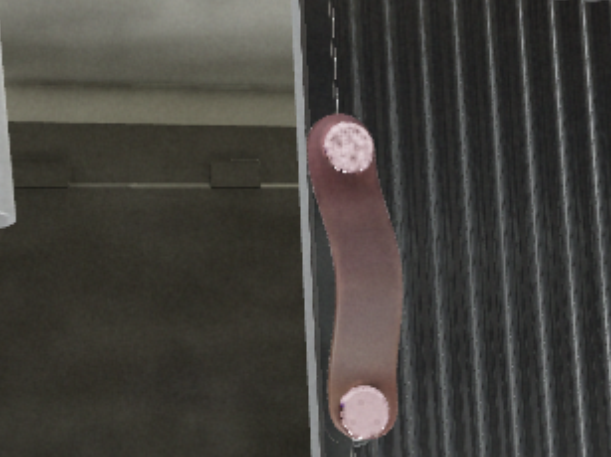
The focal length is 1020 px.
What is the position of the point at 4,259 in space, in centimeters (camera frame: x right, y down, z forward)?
(-16.2, 1.7, 53.9)

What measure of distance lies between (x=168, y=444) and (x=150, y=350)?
0.052 m

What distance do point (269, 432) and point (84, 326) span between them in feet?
0.395

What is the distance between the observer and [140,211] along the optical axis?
22.31 inches

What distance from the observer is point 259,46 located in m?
0.527

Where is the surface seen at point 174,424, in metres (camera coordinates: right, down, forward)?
(-0.073, 0.109, 0.556)

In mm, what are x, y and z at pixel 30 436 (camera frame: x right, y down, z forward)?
(-146, 111, 531)

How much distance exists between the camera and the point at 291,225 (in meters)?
0.594

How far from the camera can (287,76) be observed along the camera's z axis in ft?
1.908

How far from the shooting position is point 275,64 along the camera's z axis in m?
0.558

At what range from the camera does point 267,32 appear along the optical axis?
506 millimetres

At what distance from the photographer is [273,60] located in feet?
1.808

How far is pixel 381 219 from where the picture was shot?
0.289 metres

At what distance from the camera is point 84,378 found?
54.4 centimetres
